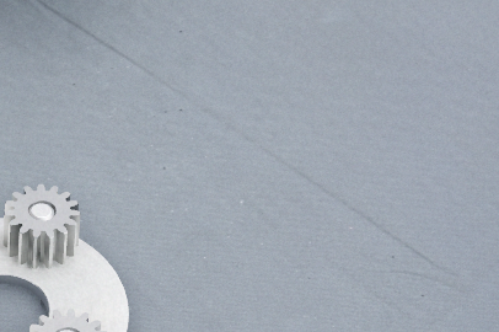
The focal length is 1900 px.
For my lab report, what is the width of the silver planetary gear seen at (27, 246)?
42 millimetres
